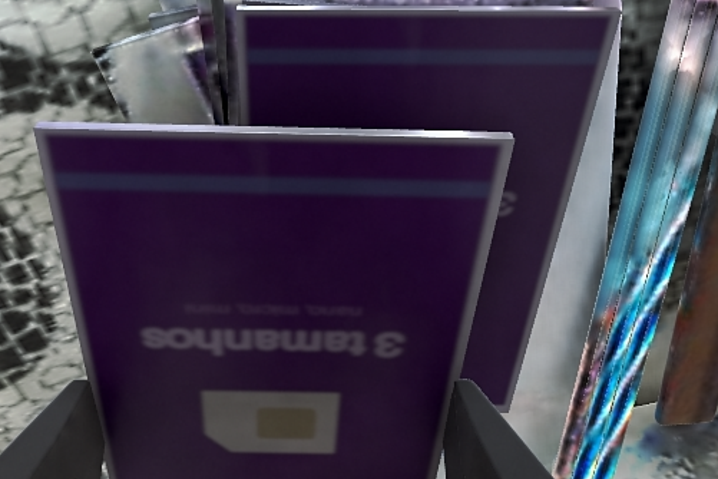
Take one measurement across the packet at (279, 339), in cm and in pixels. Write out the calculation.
Real span ≈ 5.7 cm
Edges: (79, 335), (467, 344)
Span in pixels = √((467 - 79)² + (344 - 335)²) = 388 px
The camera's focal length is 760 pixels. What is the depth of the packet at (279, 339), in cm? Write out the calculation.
Distance from the camera = focal length · real span / span in pixels = 760 · 5.7 / 388 = 11.2 cm
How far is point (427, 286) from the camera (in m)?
0.104
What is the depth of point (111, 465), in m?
0.130
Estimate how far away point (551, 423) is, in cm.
20.2
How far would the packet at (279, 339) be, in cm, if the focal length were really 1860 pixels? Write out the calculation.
Distance from the camera = focal length · real span / span in pixels = 1860 · 5.7 / 388 = 27.3 cm
